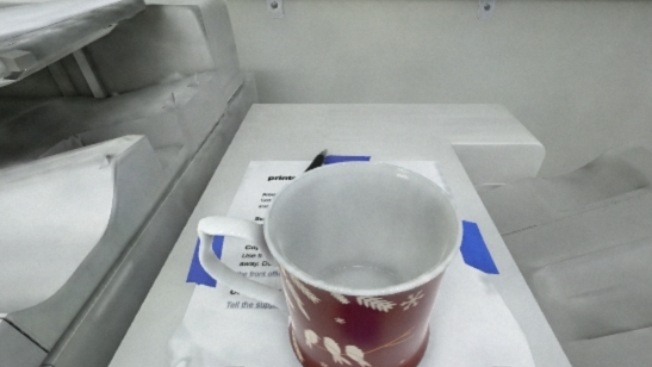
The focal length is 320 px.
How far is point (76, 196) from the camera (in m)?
0.22
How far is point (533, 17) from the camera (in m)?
0.61
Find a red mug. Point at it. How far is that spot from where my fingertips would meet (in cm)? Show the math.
Where the fingertips would meet: pixel (366, 354), depth ≈ 12.7 cm
Red mug: pixel (347, 236), depth ≈ 21.7 cm
Forward = object depth - fingertip depth = 21.7 - 12.7 = 9.0 cm
Right of the fingertips ≈ -0.9 cm
Down from the fingertips ≈ -3.9 cm
Distance = √(forward² + right² + down²) = √(9.0² + (-0.9)² + (-3.9)²) = 9.8 cm
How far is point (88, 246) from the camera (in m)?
0.21
